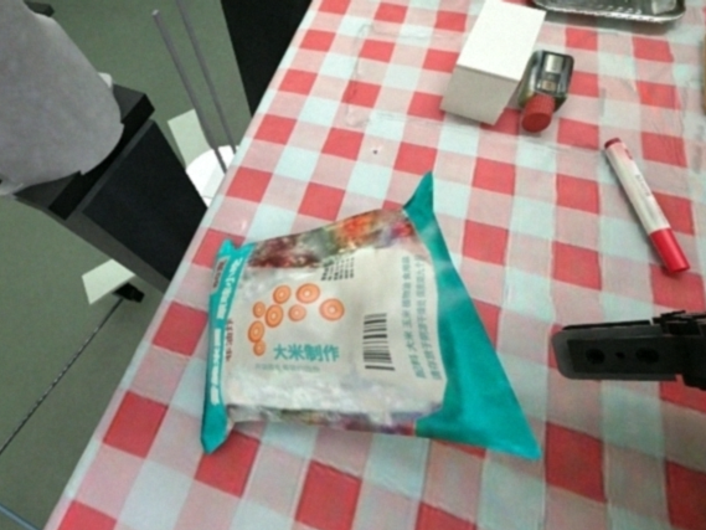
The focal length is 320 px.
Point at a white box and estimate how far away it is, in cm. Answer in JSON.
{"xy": [515, 29], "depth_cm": 33.9}
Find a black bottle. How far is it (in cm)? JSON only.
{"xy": [554, 70], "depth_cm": 35.4}
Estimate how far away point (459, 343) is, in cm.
18.2
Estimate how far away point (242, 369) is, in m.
0.225
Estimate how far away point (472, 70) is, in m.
0.322
